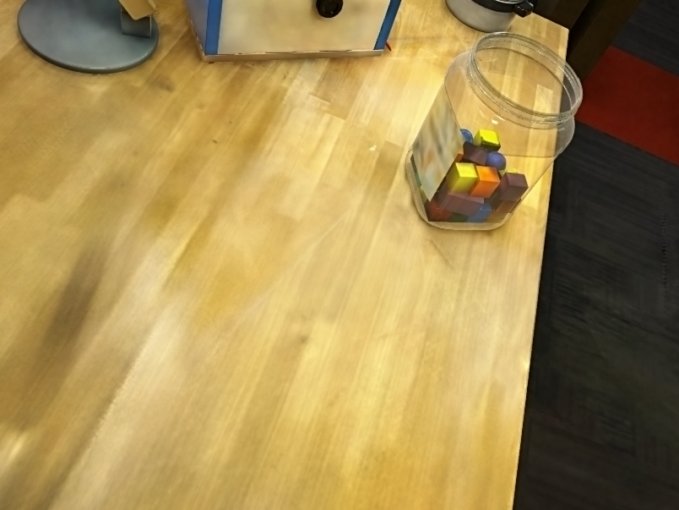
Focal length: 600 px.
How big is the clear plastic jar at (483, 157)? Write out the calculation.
Real span ≈ 21.8 cm
Edge pixels: (449, 229), (539, 42)
Span in pixels = sqrt((539 - 449)^2 + (229 - 42)^2) = 208 px
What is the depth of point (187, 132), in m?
0.66
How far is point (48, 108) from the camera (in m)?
0.62
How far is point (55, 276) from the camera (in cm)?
53.0
